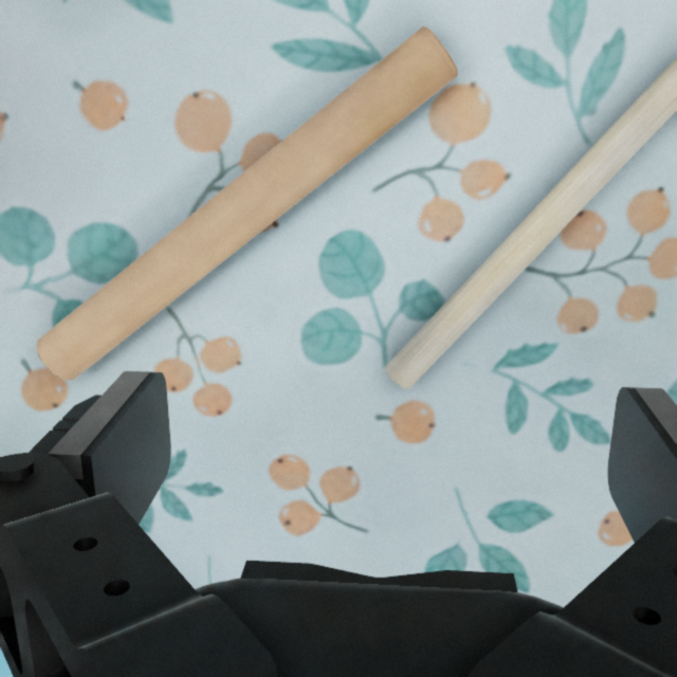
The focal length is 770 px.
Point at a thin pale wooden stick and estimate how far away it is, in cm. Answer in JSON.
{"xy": [469, 311], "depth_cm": 37.9}
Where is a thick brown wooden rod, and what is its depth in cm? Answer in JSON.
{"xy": [279, 187], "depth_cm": 35.8}
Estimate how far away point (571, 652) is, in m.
0.063
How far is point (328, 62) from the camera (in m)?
0.369
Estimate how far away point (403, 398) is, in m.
0.412
